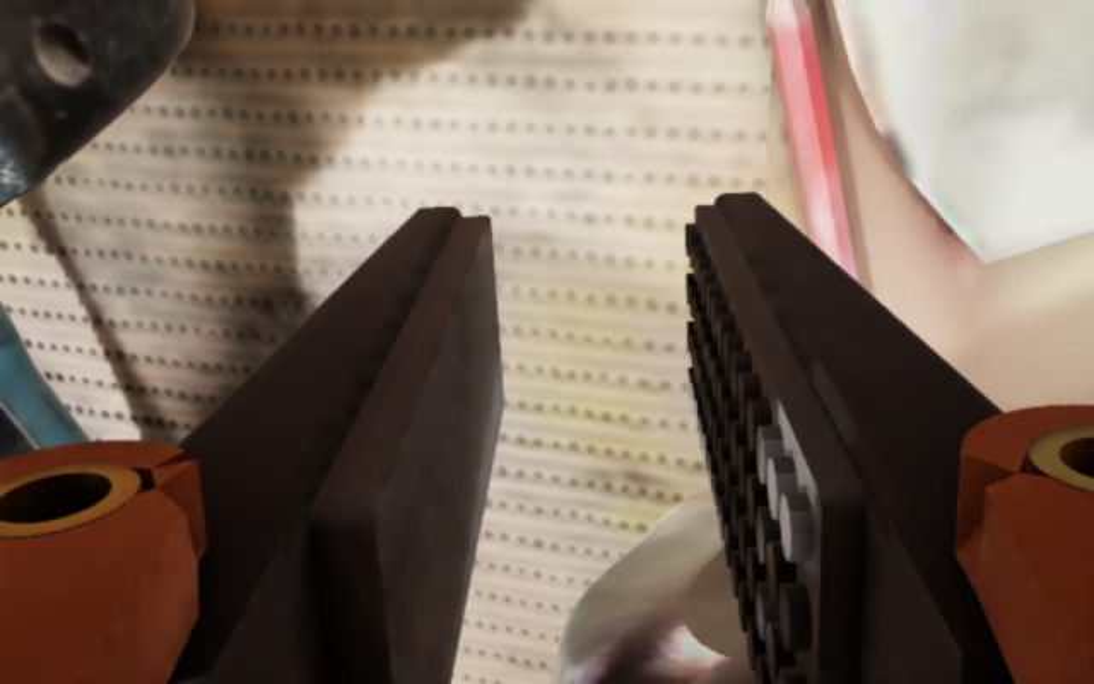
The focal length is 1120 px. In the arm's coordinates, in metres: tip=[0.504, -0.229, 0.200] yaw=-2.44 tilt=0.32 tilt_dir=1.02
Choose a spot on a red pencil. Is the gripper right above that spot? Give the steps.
Red pencil: pixel (797, 23)
Where the gripper would land: (768, 81)
Gap right in the picture: about 0.006 m
Gap up in the picture: about 0.012 m
Picture right, in the arm's axes = (cos(yaw), sin(yaw)) = (cos(-2.44), sin(-2.44)) = (-0.764, -0.645)
Picture up, in the arm's axes = (-sin(yaw), cos(yaw)) = (0.645, -0.764)
Move = gap right * picture right + gap up * picture up = 0.006 * (-0.764, -0.645) + 0.012 * (0.645, -0.764) = (0.003, -0.013) m
Goal = tip + move = (0.504, -0.229) + (0.003, -0.013) = (0.507, -0.242) m
Length of the move = sqrt(0.003^2 + (-0.013)^2) = 0.013 m
Lined up (within 0.02 m)? 0.013 < 0.02, so yes
